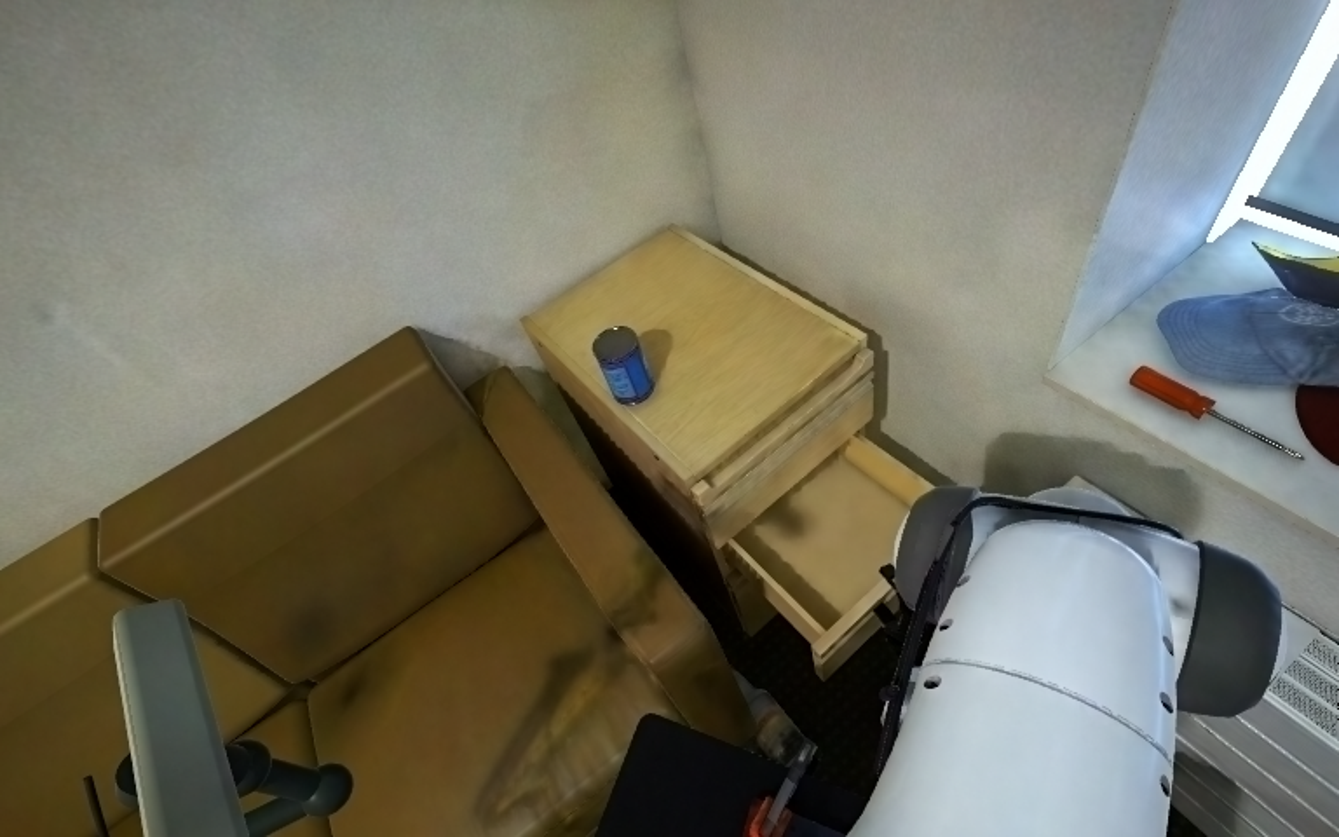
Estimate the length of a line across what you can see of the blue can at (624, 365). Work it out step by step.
Real size ~ 13.2 cm
Edges: (608, 329), (641, 402)
Size in pixels = sqrt((641 - 608)**2 + (402 - 329)**2) = 80 px
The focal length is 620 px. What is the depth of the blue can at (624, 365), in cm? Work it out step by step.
Distance from the camera = focal length * real size / size in pixels = 620 * 13.2 / 80 = 102.3 cm
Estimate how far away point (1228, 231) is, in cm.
93.9
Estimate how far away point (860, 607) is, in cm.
96.4
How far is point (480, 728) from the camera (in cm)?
104.2
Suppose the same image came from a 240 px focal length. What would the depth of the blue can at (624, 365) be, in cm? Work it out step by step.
Distance from the camera = focal length * real size / size in pixels = 240 * 13.2 / 80 = 39.6 cm
